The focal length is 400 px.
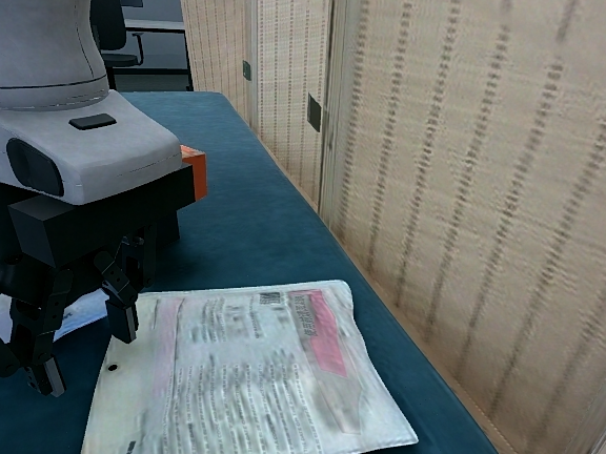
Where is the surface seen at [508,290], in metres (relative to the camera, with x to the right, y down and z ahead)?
(0.300, 0.093, 0.567)

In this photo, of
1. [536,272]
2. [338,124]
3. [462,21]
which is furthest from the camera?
[338,124]

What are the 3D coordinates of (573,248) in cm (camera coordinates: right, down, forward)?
(34.7, 2.8, 49.2)

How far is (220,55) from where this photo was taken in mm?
1476

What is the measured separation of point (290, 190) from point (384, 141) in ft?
0.601

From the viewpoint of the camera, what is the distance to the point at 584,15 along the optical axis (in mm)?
406

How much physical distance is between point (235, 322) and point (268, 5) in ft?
3.593

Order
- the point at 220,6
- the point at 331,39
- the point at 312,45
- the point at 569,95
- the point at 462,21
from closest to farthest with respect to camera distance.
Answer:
the point at 569,95, the point at 462,21, the point at 331,39, the point at 312,45, the point at 220,6

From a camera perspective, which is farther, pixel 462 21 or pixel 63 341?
pixel 462 21

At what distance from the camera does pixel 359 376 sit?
1.092 ft

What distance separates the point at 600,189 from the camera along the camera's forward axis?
45.2 cm

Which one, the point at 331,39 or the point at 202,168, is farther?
the point at 331,39

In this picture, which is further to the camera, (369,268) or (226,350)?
(369,268)

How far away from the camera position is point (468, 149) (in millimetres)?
531

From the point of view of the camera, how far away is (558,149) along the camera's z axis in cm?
46.4

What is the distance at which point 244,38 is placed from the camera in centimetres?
131.9

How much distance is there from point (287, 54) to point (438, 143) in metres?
0.780

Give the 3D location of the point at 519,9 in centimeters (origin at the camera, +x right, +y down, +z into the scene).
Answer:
(24.5, -24.6, 44.0)

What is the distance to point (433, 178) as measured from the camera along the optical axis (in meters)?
0.576

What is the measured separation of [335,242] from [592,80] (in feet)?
1.159

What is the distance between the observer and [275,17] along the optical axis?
3.874ft

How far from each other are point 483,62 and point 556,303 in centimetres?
33.6

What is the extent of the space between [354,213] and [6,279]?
517mm
